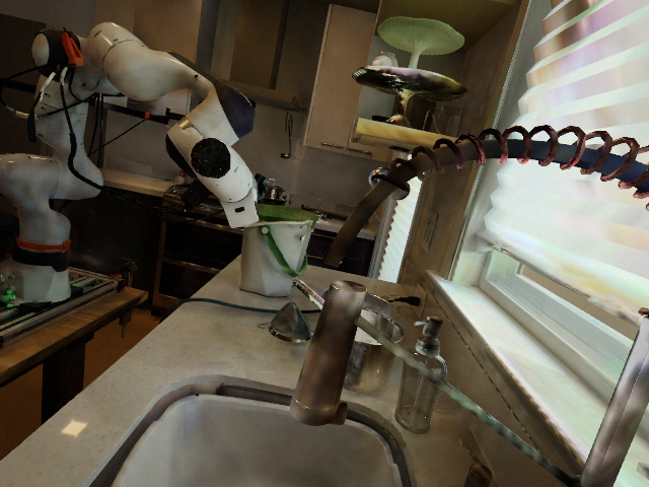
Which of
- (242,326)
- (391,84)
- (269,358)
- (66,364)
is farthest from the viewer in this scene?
(66,364)

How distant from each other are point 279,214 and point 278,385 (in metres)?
0.50

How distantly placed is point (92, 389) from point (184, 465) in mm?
208

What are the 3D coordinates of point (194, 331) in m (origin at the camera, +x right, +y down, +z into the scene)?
(-0.276, 0.186, 0.799)

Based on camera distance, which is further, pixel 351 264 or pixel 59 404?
pixel 351 264

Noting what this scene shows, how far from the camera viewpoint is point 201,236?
8.305ft

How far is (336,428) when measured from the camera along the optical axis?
2.165ft

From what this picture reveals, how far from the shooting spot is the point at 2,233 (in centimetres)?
103.4

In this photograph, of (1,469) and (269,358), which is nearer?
(1,469)

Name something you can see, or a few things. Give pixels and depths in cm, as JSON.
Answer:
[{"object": "small cake stand", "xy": [434, 41], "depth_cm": 97.6}, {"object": "conical mesh strainer", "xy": [289, 323], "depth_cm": 85.5}]

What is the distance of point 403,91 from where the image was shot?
1.01 meters

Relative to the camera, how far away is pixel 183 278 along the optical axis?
259.4cm

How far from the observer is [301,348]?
82.1 cm

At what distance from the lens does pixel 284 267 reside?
1.01 metres

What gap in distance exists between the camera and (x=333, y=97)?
2693 mm

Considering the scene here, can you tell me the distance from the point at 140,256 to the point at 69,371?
1648 millimetres

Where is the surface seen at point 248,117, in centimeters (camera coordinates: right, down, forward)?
(-14.5, -24.2, 72.3)

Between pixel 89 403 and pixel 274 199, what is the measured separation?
7.953 ft
